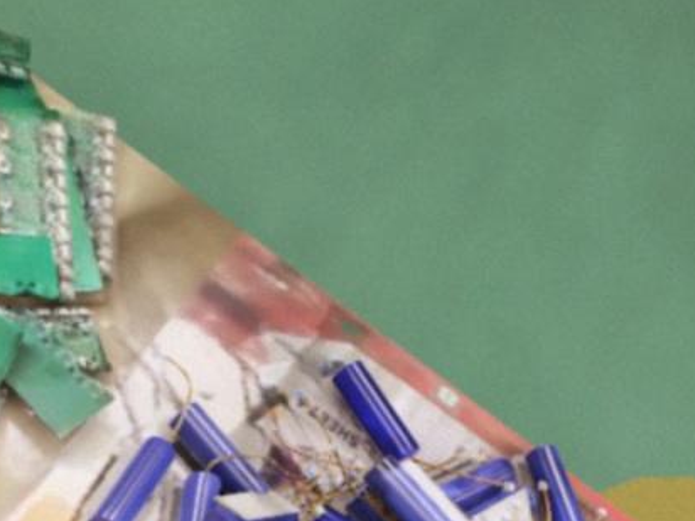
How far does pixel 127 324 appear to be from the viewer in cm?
86.3

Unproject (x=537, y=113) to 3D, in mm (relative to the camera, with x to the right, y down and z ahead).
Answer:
(294, -228, 2476)

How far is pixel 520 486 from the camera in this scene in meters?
0.91

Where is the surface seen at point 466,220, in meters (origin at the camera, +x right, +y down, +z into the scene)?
(0.168, -0.057, 2.242)

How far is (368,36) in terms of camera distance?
94.38 inches

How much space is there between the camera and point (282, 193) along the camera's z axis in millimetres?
2099

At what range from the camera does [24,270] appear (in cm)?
83.0

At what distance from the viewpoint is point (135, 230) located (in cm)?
91.0

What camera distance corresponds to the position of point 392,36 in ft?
7.96

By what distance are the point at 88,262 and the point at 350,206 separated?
1291 millimetres

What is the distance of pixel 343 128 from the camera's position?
223.8cm

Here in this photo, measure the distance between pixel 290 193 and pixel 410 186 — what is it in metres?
0.21
